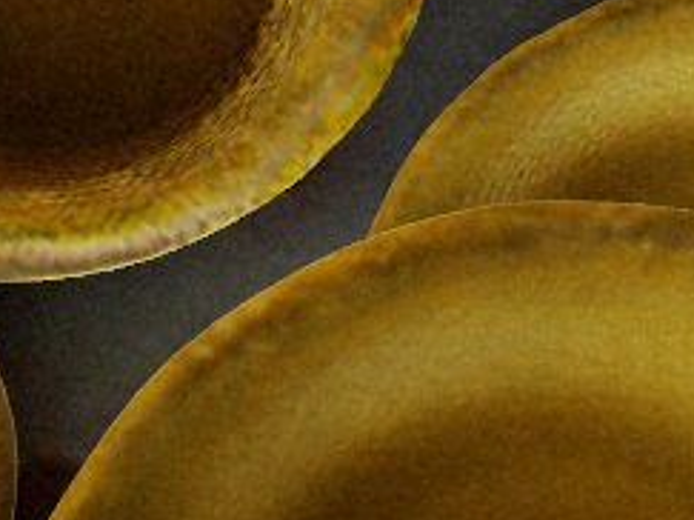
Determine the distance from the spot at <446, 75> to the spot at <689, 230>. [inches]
2.8

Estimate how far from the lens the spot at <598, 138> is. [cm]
15.8

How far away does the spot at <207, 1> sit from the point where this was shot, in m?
0.165

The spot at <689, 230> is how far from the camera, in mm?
99

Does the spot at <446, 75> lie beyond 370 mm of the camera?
No.

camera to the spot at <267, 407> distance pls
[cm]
10.1

